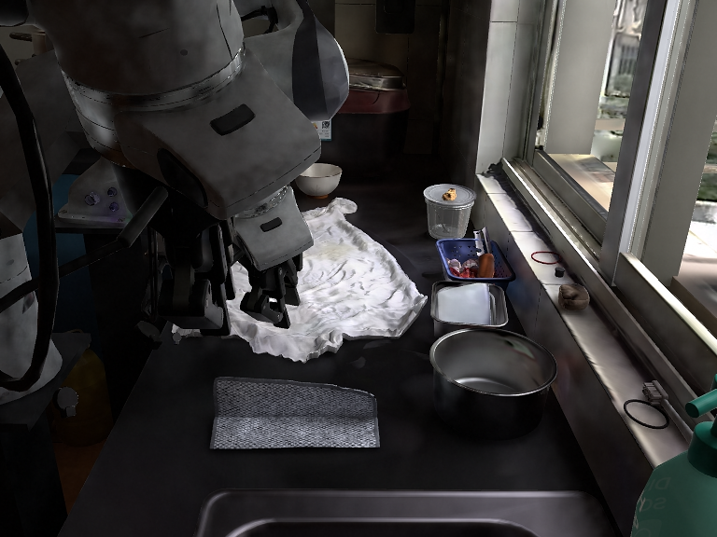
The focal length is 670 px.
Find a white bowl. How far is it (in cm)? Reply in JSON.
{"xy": [318, 173], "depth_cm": 152.0}
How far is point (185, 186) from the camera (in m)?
0.309
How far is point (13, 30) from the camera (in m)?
2.047
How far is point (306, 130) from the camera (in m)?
0.317
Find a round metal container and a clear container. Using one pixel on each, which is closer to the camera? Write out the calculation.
Round metal container: pixel (515, 368), depth ≈ 81.7 cm
Clear container: pixel (449, 223), depth ≈ 124.0 cm
Depths: 81.7 < 124.0
Closer: round metal container
